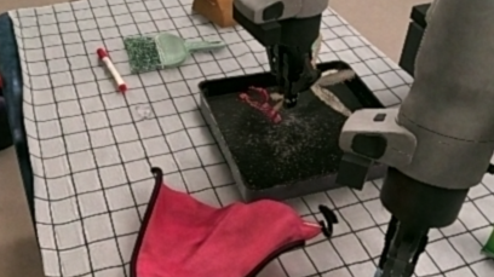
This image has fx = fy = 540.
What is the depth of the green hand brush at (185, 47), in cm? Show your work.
True span ≈ 19.4 cm
Endpoints: (127, 55), (226, 42)
Span in the image = √((226 - 127)² + (55 - 42)²) = 100 px
Depth = focal length × true span / span in the image = 540 × 19.4 / 100 = 104.8 cm
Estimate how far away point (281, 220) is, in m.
0.64
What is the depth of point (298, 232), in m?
0.63
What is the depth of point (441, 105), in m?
0.44
